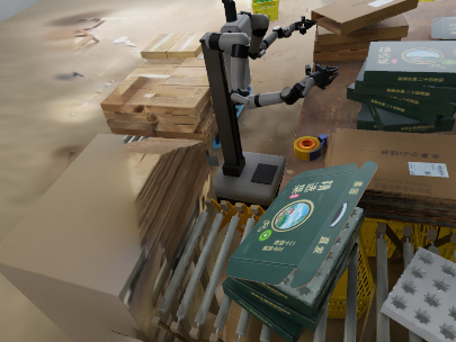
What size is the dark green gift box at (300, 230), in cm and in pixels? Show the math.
Physical size ≈ 51.9 cm
Opposite edges: (268, 292), (336, 165)
Apparent size = sqrt((336 - 268)^2 + (292 - 165)^2) = 144 px
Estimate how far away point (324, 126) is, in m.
1.900
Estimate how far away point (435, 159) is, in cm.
137.2
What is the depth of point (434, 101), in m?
1.487
